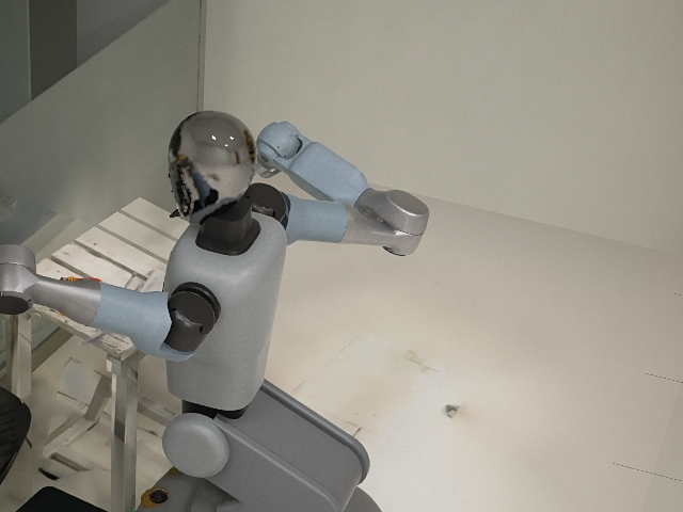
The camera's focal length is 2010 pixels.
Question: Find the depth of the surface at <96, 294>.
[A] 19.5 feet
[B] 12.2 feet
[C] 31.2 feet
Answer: B

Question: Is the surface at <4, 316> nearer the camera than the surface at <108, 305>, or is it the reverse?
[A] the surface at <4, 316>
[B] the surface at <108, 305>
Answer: B

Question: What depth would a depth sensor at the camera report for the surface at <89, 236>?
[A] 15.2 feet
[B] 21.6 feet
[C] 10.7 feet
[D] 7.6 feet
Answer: A

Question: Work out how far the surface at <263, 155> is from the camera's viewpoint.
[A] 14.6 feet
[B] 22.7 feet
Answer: A

